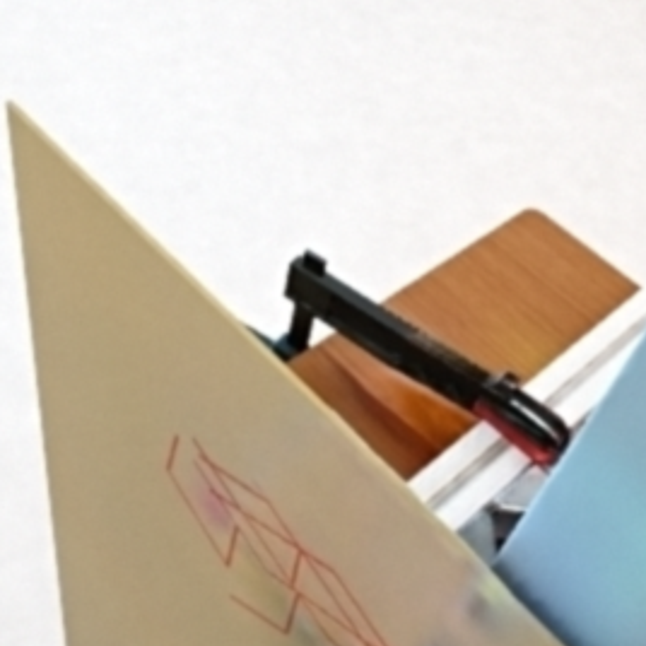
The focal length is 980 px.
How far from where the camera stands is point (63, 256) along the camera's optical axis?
564mm

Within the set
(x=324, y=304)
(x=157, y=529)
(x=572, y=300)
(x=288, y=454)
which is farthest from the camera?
(x=572, y=300)

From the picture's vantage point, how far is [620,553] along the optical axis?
1.149ft

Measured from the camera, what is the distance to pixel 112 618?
877 millimetres

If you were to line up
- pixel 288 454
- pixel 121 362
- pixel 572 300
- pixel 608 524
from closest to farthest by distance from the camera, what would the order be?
pixel 608 524 → pixel 288 454 → pixel 121 362 → pixel 572 300

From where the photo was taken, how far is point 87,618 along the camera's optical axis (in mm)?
949

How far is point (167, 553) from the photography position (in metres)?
0.674

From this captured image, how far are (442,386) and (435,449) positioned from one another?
43 mm

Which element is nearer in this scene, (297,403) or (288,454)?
(297,403)

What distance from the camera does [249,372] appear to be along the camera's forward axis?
457 millimetres

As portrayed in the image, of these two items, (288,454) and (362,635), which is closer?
(288,454)

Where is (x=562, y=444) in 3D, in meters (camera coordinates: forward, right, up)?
(0.571, 0.139, -0.070)

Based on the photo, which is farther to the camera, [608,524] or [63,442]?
[63,442]

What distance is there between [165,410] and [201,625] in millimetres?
209

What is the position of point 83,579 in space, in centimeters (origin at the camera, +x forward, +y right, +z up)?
(89.2, -21.5, -22.9)

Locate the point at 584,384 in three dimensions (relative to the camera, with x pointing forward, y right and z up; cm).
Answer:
(61.7, 16.4, -3.8)

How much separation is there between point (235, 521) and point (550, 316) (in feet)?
0.926

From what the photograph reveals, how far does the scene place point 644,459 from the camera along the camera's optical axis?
12.78 inches

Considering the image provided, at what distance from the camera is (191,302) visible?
0.468 m

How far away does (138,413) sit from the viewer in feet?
1.939

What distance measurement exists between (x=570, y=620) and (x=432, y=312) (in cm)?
32.8

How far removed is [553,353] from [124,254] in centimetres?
32.2

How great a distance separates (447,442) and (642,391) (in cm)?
31.2
